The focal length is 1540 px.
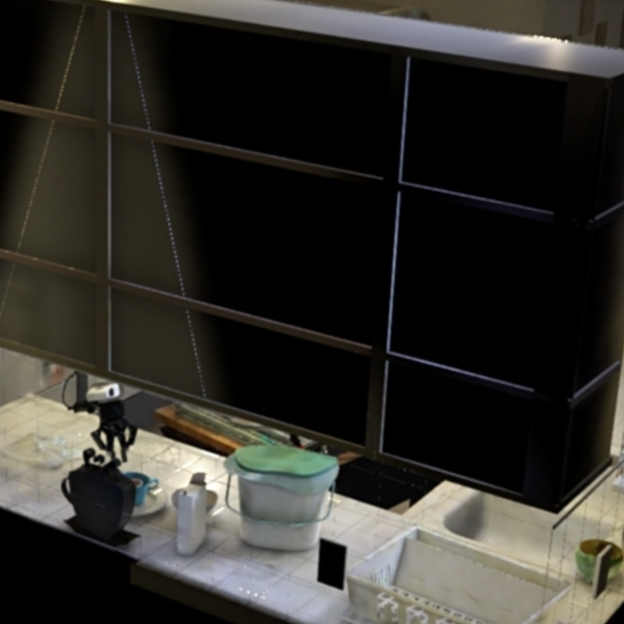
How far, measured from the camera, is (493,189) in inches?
120.14

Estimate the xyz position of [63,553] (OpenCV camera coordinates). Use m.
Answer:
(-0.658, 0.640, 4.052)

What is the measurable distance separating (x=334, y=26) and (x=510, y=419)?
0.903m

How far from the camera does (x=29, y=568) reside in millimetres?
4140

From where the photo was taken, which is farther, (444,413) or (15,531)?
(15,531)

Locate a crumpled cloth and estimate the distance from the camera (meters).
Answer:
(46,461), 4.326 meters

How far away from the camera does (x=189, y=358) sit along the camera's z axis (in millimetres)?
3589

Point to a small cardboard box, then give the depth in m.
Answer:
[191, 512], 3.855 m

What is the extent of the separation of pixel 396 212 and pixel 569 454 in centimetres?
61.4

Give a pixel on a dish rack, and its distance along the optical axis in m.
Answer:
[445, 561], 3.707 m

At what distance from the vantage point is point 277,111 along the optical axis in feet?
10.749

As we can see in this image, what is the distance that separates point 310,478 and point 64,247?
83.5 cm

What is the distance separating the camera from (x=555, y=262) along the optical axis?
3014 mm

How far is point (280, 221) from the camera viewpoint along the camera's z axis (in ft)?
10.980

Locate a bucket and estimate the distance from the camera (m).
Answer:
[306,481], 3.846 m

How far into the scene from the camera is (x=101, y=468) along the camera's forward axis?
3914 millimetres

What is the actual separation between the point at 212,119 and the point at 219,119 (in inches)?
0.81

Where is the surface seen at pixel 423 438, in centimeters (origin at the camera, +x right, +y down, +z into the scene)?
(23.9, 27.2, 329.8)

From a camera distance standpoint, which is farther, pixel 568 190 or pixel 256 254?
pixel 256 254

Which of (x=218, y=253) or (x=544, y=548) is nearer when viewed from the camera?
(x=218, y=253)

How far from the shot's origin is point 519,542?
4.413 metres
